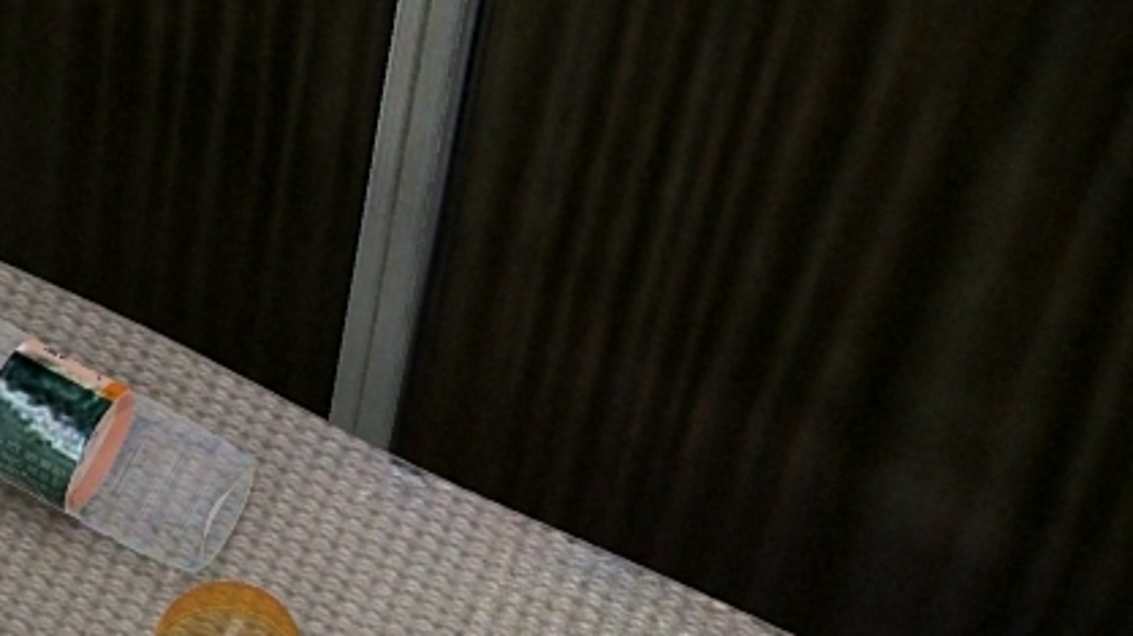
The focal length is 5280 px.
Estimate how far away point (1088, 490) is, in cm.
251.7
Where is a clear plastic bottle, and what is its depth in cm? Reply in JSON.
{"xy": [169, 463], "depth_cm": 237.6}
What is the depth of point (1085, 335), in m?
2.419
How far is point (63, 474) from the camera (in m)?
2.385
